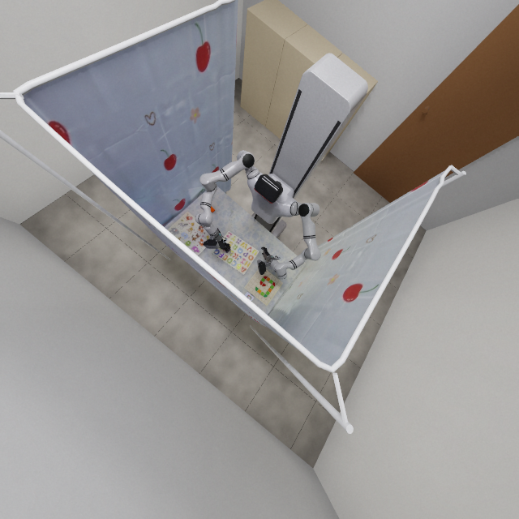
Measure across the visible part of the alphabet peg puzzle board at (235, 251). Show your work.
Real size ≈ 23.0 cm
Opposite edges: (227, 264), (243, 240)
Size in the image = √((243 - 227)² + (264 - 240)²) = 29 px
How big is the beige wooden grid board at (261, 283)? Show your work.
Real size ≈ 22.2 cm
Opposite edges: (252, 276), (274, 294)
Size in the image = √((274 - 252)² + (294 - 276)²) = 28 px
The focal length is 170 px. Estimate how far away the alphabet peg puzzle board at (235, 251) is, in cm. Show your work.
Depth = focal length × real size / size in the image = 170 × 23.0 / 29 = 134.8 cm
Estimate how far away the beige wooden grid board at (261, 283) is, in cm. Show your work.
Depth = focal length × real size / size in the image = 170 × 22.2 / 28 = 134.8 cm
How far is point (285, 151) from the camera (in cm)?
92.1
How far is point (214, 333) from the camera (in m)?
1.882
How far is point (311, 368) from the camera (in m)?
1.983
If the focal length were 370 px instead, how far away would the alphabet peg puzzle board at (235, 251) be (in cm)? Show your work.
Depth = focal length × real size / size in the image = 370 × 23.0 / 29 = 293.4 cm
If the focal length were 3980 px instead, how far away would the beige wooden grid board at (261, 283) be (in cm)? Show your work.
Depth = focal length × real size / size in the image = 3980 × 22.2 / 28 = 3155.6 cm
